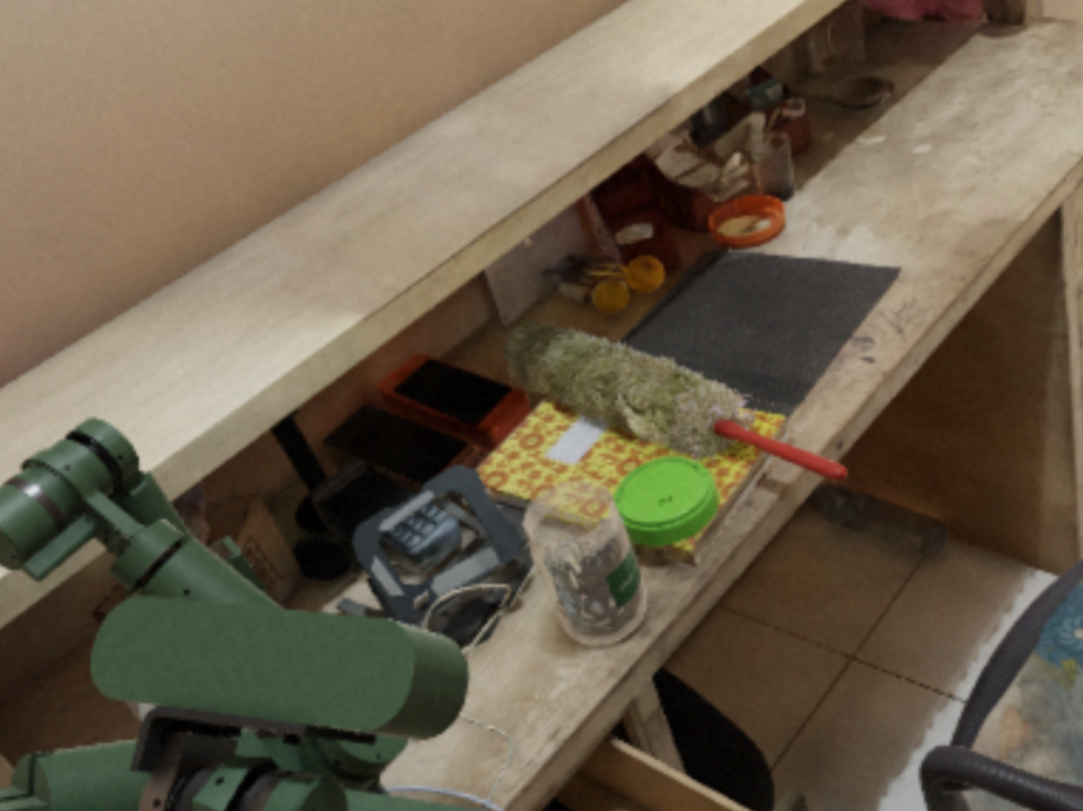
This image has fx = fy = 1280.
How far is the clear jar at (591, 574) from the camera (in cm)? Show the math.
Real size ≈ 16.6 cm
Edge pixels: (556, 485), (618, 640)
Size in the image = √((618 - 556)² + (640 - 485)²) = 167 px
Distance from the camera = focal length × real size / size in the image = 1280 × 16.6 / 167 = 127.2 cm
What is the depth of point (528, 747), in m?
1.186
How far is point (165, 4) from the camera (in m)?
1.333
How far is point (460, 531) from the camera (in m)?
1.424
